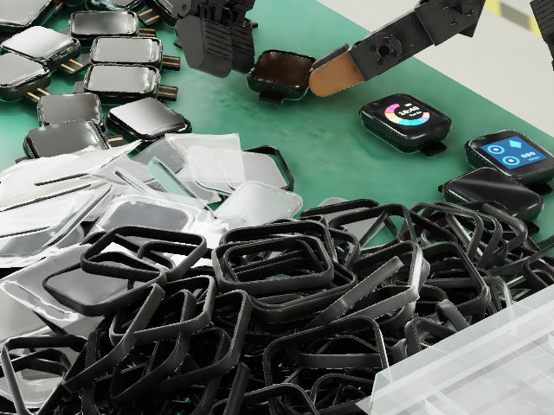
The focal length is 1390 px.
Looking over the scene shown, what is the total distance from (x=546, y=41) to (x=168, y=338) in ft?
1.797

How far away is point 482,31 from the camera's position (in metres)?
2.589

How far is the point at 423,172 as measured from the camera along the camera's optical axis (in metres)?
0.728

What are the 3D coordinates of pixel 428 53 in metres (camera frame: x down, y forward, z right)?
(-0.279, 2.507, 0.274)

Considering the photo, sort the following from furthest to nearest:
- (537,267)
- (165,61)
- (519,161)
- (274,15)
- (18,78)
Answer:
(274,15) → (165,61) → (18,78) → (519,161) → (537,267)

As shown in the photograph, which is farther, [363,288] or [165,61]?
[165,61]

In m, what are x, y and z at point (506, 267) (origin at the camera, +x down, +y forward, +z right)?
(0.027, 0.630, 0.104)

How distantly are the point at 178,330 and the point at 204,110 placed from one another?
1.003 ft

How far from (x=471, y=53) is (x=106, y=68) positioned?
179.3 cm

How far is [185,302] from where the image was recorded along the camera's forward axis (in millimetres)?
499

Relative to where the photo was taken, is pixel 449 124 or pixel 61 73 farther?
pixel 61 73

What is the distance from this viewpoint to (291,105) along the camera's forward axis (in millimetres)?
782

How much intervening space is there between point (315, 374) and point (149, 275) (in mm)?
76

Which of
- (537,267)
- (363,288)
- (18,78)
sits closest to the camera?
(363,288)

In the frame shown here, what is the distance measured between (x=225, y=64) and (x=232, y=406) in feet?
1.076

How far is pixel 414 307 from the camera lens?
520 mm

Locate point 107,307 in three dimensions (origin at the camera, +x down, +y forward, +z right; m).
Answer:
(0.036, 0.507, -0.062)

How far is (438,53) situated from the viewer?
2.508m

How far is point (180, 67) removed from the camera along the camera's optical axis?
2.677 feet

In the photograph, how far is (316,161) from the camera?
28.87 inches

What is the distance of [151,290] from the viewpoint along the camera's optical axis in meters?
0.505

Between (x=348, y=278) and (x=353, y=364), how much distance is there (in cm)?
4.6

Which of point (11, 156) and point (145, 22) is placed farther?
point (145, 22)
